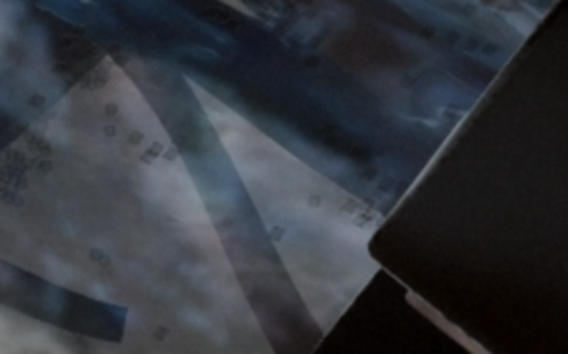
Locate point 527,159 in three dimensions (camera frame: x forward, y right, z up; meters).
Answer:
(0.225, 0.019, 0.001)

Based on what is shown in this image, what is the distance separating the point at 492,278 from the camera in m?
0.24

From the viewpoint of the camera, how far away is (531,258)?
0.23m

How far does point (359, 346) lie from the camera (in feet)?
0.98

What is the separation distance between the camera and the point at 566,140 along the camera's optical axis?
0.720 feet

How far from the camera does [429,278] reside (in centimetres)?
24.8

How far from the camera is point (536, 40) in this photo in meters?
0.21

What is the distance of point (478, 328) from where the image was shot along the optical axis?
249mm

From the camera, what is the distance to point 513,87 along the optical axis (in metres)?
0.22

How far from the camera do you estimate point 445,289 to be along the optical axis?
0.25 m

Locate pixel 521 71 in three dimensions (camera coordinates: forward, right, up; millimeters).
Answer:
(216, 18, 8)
